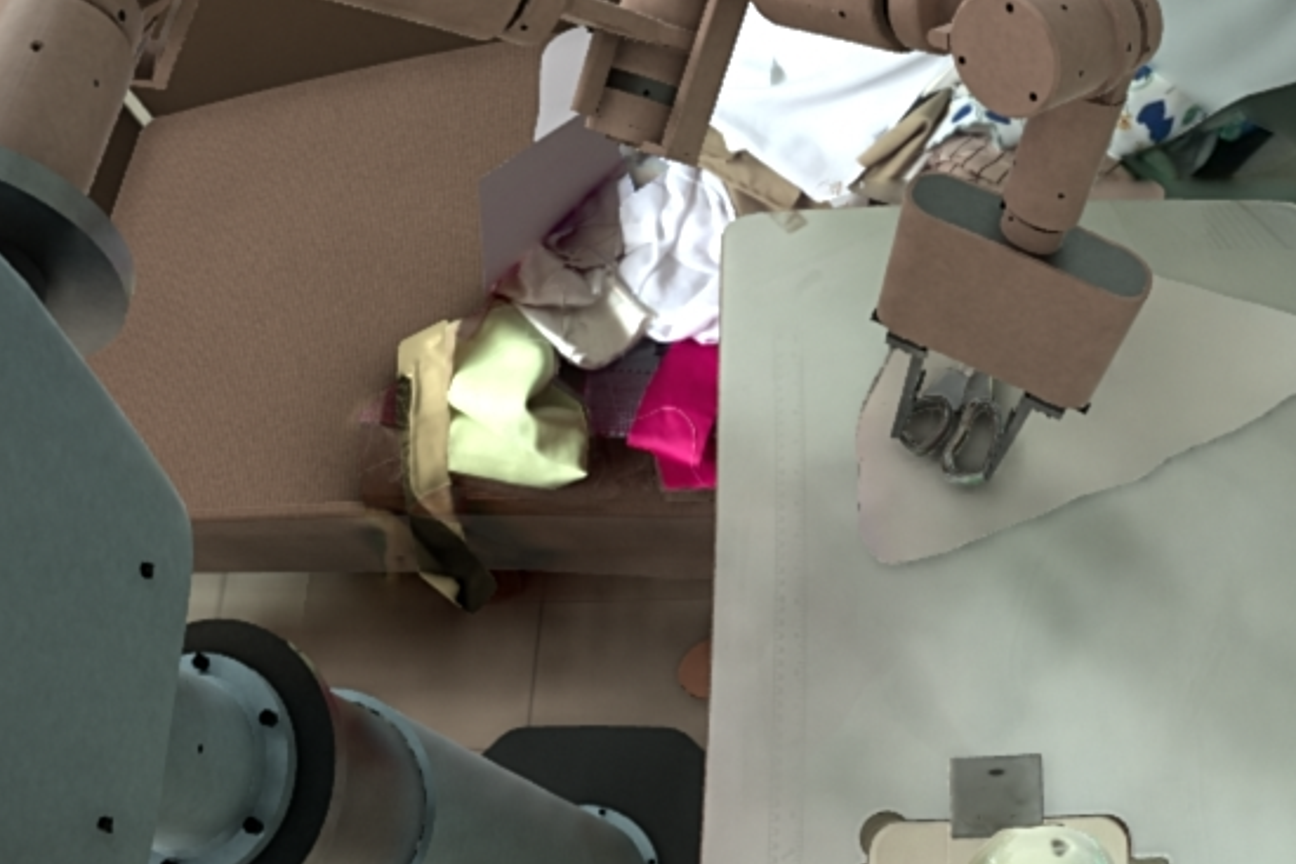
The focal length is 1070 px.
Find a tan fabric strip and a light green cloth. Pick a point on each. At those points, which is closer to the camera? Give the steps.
Tan fabric strip: at (422, 434), depth ~ 132.4 cm
Light green cloth: at (512, 408), depth ~ 120.0 cm
Compare the depths: 120.0 < 132.4
Answer: light green cloth
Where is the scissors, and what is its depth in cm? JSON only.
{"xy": [960, 396], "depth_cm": 76.7}
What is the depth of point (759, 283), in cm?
86.5
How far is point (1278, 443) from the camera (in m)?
0.696
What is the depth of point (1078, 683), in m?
0.677
